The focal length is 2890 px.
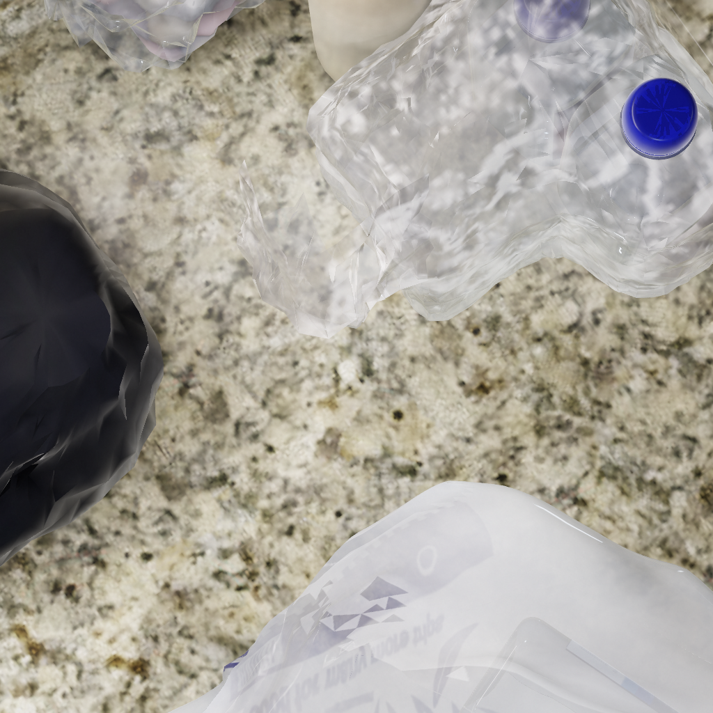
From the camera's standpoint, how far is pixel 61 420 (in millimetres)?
1220

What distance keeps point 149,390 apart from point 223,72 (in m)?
0.184

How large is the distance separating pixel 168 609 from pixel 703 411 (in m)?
0.264

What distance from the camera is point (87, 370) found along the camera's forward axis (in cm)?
120.7

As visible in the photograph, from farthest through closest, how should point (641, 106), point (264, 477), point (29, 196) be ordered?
point (264, 477) → point (29, 196) → point (641, 106)

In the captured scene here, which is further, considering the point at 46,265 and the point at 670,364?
the point at 670,364

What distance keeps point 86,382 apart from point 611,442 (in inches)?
10.45

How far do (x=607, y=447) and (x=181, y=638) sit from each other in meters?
0.216

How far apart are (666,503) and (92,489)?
265 millimetres

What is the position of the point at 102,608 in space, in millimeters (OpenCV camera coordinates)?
(-117, 117, 1335)

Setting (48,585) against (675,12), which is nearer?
(675,12)

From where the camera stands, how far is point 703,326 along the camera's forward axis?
1.345 metres

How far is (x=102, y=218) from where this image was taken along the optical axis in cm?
136.3

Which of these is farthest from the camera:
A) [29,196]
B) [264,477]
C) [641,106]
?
[264,477]

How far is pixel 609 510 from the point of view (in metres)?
1.334

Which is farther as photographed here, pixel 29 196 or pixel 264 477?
pixel 264 477

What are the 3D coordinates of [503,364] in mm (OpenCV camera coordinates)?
(68, 4, 1346)

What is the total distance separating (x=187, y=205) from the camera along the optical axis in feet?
4.470

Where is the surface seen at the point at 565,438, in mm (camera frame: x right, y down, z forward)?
(97, 38, 1339)

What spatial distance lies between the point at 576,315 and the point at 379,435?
0.108m

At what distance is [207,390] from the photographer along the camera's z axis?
134.9cm

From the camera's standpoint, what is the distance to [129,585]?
1.337m

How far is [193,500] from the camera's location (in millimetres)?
1341
